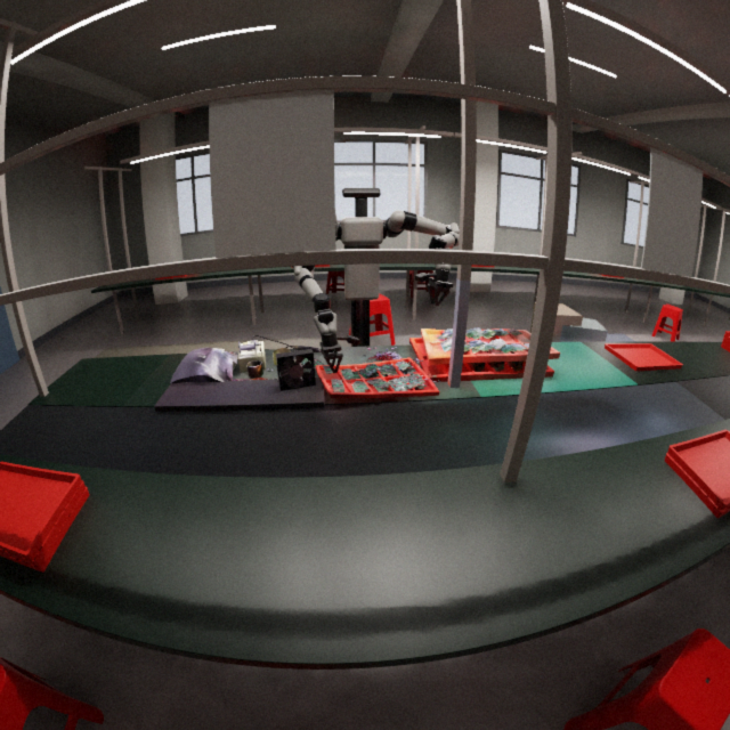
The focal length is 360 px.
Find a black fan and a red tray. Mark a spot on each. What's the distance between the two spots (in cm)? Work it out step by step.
Black fan: pixel (288, 373), depth ≈ 124.7 cm
Red tray: pixel (427, 389), depth ≈ 129.9 cm
Gap in the image plane ≈ 49.5 cm
Depth gap = 129.9 - 124.7 = 5.2 cm
Straight-line distance = √(gap in the image plane² + depth gap²) = √(49.5² + 5.2²) = 49.8 cm
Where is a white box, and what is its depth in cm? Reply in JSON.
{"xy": [258, 354], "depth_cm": 144.0}
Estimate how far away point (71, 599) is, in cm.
47.1
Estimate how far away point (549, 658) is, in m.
0.901
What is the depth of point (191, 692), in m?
0.789
